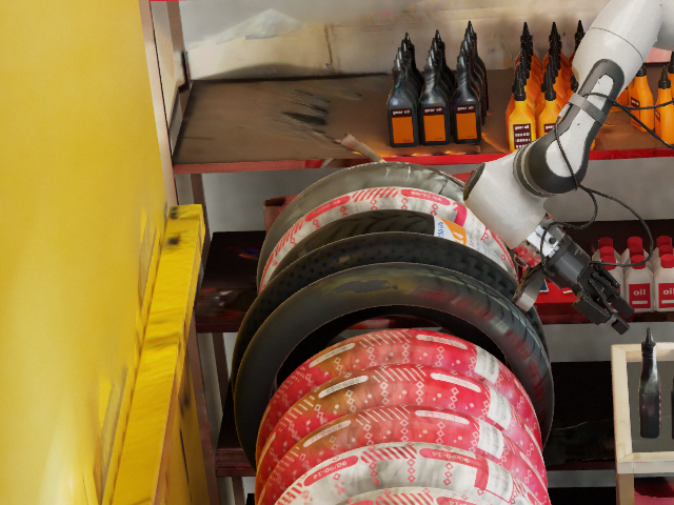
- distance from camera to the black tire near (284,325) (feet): 13
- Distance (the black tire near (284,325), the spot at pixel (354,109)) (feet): 3
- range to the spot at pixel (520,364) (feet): 13
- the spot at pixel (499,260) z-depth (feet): 14
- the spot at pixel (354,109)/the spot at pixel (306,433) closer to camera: spot at pixel (306,433)
